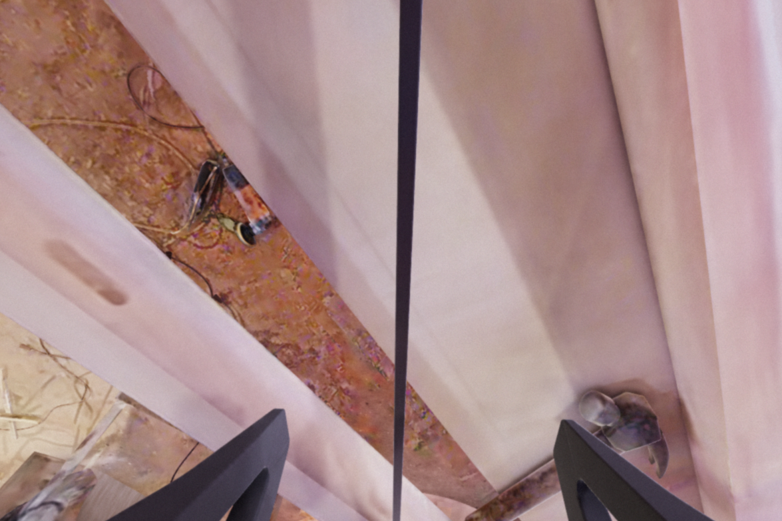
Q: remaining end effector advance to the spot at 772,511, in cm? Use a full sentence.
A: Ignoring sideways offset, the spot at 772,511 is ahead of the fingertips along the approach axis by 14.9 cm.
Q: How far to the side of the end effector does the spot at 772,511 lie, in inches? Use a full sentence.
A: Centering the tool tip on the spot at 772,511 calls for a sideways translation of 13.1 in right.
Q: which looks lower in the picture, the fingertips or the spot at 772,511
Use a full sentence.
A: In the picture, the spot at 772,511 appears lower than the fingertips.
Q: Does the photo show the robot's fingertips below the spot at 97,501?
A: No.
